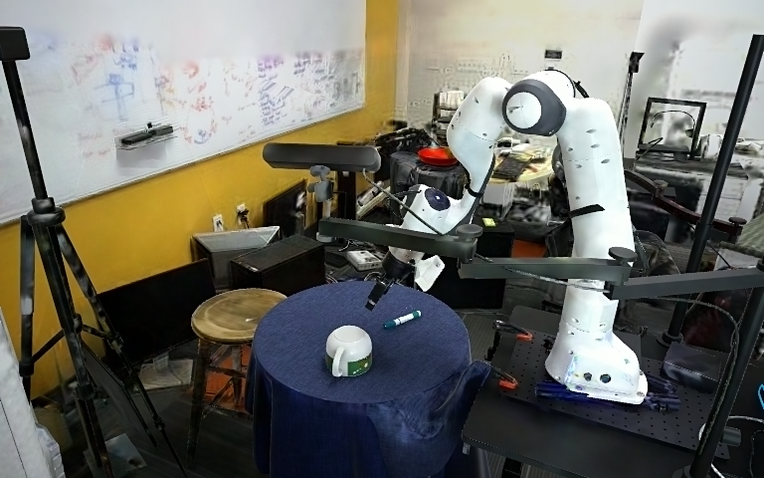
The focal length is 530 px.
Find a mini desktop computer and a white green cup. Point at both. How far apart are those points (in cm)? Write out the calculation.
Mini desktop computer: at (700, 369), depth ~ 124.6 cm
White green cup: at (351, 339), depth ~ 132.9 cm
Gap across the image ~ 82.4 cm
Depth gap = 132.9 - 124.6 = 8.3 cm
Straight-line distance = sqrt(gap across the image**2 + depth gap**2) = sqrt(82.4**2 + 8.3**2) = 82.8 cm
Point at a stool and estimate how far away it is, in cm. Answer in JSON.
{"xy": [238, 321], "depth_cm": 180.9}
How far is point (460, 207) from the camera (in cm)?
131.0
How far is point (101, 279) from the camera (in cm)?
231.1
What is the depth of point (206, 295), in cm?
246.7
